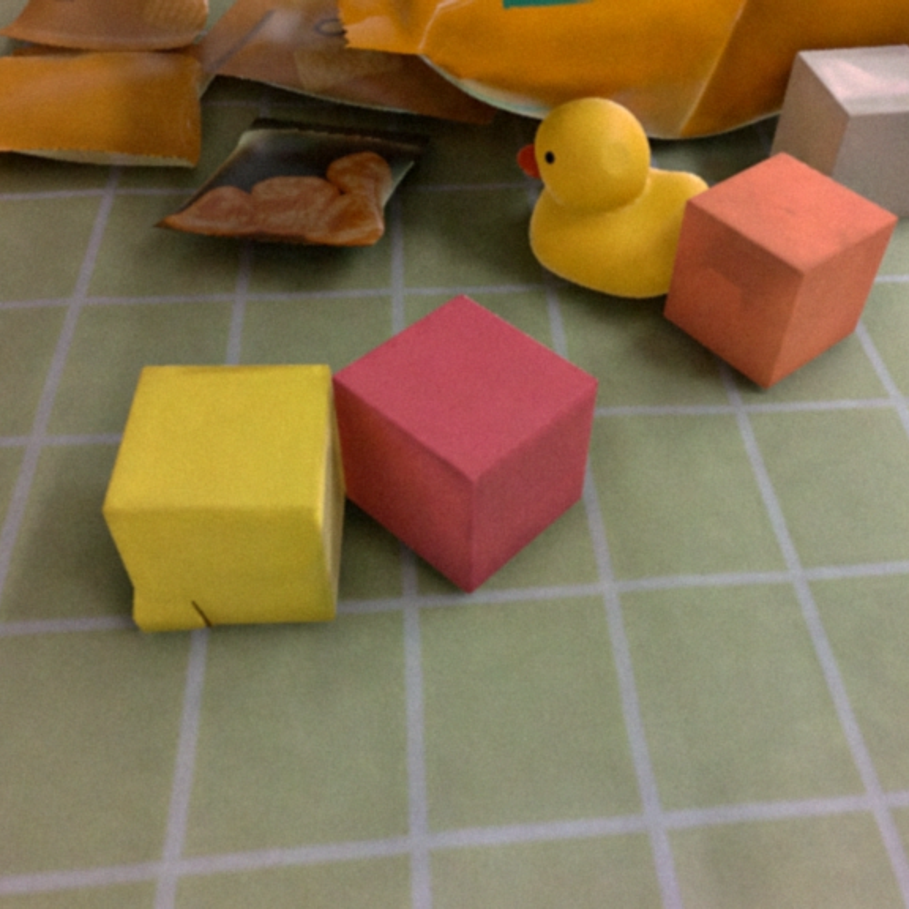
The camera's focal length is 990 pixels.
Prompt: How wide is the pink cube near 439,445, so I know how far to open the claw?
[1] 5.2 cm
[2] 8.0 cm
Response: 1

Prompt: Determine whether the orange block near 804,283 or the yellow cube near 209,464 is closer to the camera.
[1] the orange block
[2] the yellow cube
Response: 2

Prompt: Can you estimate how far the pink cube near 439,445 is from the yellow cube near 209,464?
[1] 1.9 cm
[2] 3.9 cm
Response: 2

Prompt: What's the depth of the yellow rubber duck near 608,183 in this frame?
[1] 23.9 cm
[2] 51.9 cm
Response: 1

